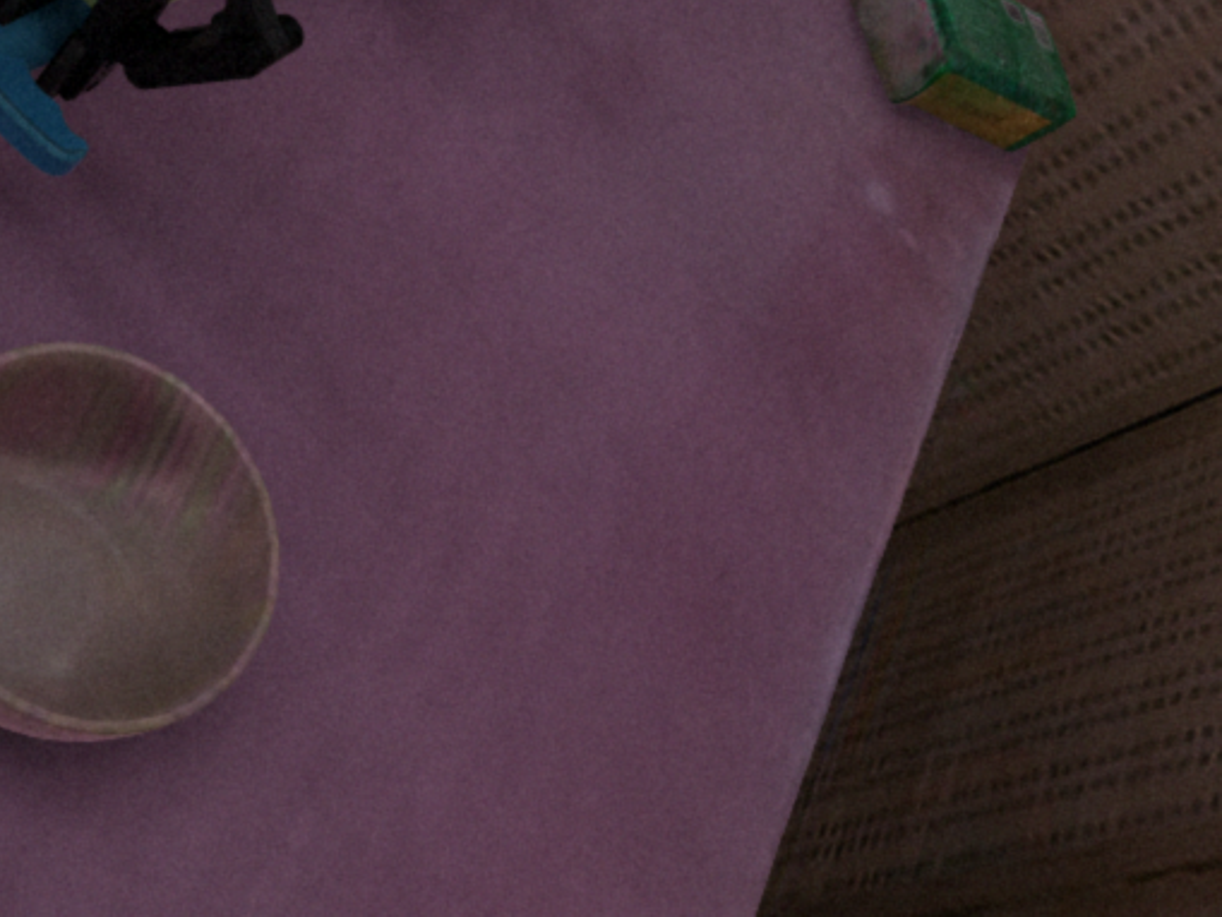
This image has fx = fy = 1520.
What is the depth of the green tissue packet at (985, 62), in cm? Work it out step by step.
Real size ≈ 16.6 cm
Opposite edges: (849, 4), (1073, 99)
Apparent size = √((1073 - 849)² + (99 - 4)²) = 243 px
Distance = focal length × real size / apparent size = 1520 × 16.6 / 243 = 103.8 cm
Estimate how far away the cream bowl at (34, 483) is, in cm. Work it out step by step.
Real size ≈ 12.2 cm
Opposite edges: (80, 343), (80, 741)
Apparent size = 741 - 343 = 398 px
Distance = focal length × real size / apparent size = 1520 × 12.2 / 398 = 46.6 cm
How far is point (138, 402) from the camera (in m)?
0.49
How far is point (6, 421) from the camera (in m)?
0.48
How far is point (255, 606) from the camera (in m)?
0.47
